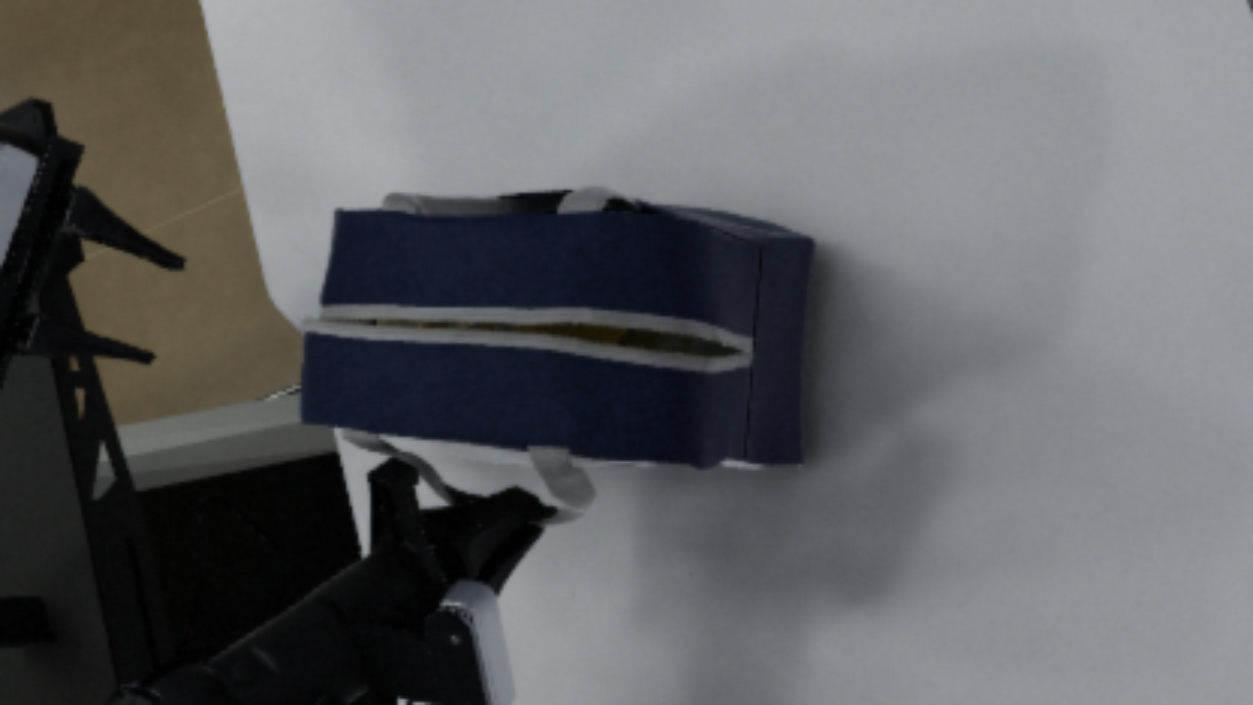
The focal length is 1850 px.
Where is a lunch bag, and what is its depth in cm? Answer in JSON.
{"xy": [374, 363], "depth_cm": 95.4}
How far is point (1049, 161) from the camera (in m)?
0.980
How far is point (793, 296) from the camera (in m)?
1.000
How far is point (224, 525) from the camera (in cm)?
168.0
